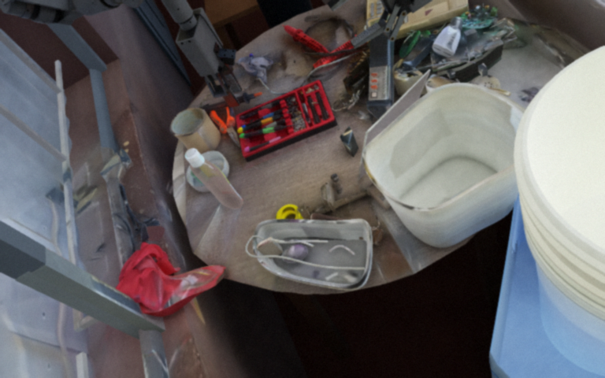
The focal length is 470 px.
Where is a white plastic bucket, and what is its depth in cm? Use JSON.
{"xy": [440, 150], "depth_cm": 82.0}
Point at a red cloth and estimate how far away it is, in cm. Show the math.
Location: (147, 274)
Edge pixels: (121, 269), (198, 294)
Apparent size = sqrt((198 - 121)^2 + (294 - 269)^2) = 81 px
Physical size: about 14.2 cm
Depth = focal length * physical size / apparent size = 470 * 14.2 / 81 = 82.4 cm
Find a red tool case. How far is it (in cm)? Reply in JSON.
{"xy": [302, 95], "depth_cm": 106.1}
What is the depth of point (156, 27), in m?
2.37
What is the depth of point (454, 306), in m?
1.42
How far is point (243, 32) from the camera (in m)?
2.63
